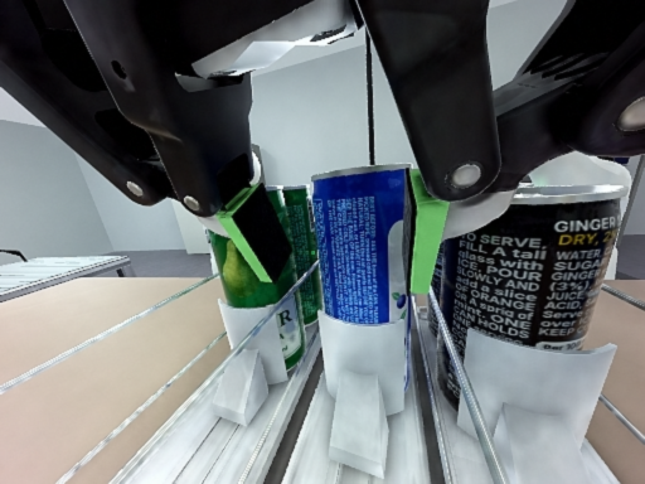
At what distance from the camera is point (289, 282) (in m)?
0.131

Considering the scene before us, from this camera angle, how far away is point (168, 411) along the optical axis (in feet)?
0.442

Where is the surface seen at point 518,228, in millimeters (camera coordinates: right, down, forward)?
(68, -5, 67)

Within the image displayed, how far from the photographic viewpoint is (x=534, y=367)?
0.244ft

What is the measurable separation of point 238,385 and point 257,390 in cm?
1.2

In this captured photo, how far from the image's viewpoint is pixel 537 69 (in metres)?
0.036

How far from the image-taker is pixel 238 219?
63 millimetres

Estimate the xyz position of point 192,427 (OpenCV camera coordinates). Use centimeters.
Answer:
(-7.8, 11.1, 11.5)

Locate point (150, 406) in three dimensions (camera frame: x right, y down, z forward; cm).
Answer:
(-12.5, 11.9, 14.0)

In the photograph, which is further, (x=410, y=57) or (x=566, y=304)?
(x=566, y=304)

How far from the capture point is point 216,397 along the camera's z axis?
119 millimetres

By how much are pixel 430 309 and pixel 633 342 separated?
154mm

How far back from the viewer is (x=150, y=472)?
0.319 ft

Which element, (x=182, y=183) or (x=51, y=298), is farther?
(x=51, y=298)

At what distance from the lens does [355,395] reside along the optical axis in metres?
0.100

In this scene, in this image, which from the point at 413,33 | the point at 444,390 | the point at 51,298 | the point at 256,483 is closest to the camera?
the point at 413,33

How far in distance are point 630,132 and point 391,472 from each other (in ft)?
0.447

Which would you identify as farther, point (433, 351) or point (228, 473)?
point (433, 351)

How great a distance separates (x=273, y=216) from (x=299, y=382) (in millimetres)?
121

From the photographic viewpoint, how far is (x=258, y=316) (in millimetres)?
120

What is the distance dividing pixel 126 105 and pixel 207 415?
162mm

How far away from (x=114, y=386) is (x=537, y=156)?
27.9 centimetres

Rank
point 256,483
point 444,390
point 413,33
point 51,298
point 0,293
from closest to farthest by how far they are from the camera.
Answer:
1. point 413,33
2. point 256,483
3. point 444,390
4. point 51,298
5. point 0,293
